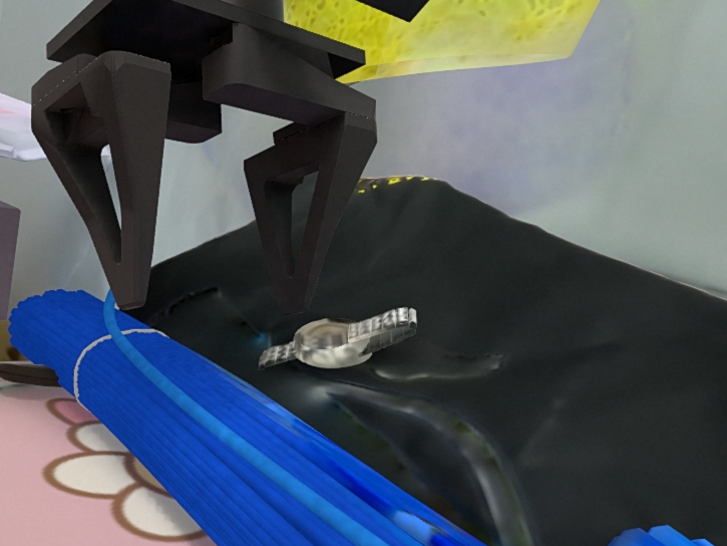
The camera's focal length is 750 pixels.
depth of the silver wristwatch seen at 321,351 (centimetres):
34.0
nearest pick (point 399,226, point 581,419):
point 581,419
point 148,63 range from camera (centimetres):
22.7
